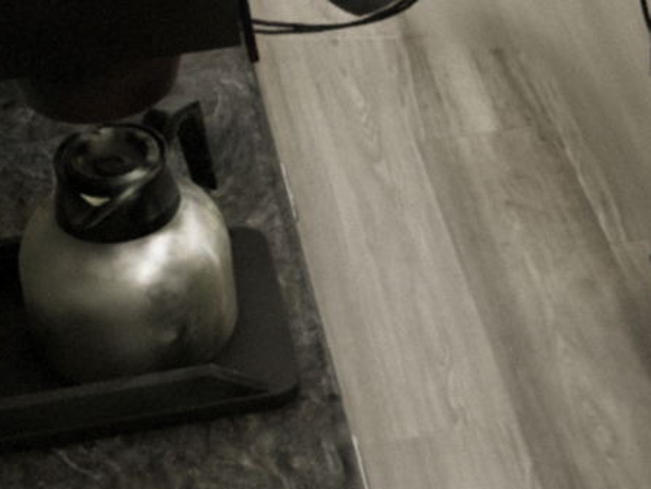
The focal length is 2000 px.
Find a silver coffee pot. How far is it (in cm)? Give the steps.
Position in the image: (81, 266)
Edge pixels: (18, 261), (224, 223)
Apparent span = √((224 − 18)² + (261 − 223)²) = 209 px
Actual span ≈ 16.1 cm
Distance from the camera = focal length × actual span ÷ apparent span = 2000 × 16.1 ÷ 209 = 154.1 cm
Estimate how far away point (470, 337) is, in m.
2.900
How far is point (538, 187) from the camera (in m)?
3.189
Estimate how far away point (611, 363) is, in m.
2.832
